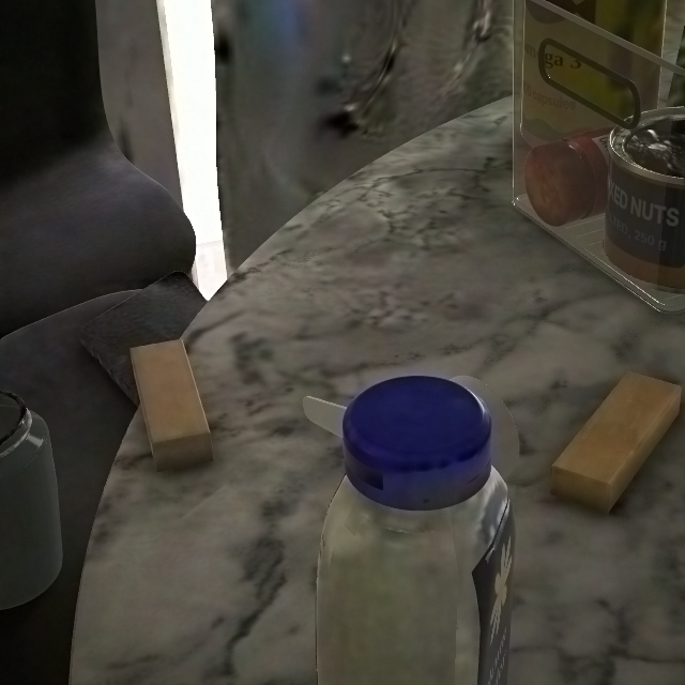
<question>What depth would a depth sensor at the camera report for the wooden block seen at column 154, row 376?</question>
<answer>About 58.6 centimeters</answer>
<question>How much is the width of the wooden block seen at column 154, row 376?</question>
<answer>About 2.5 centimeters</answer>
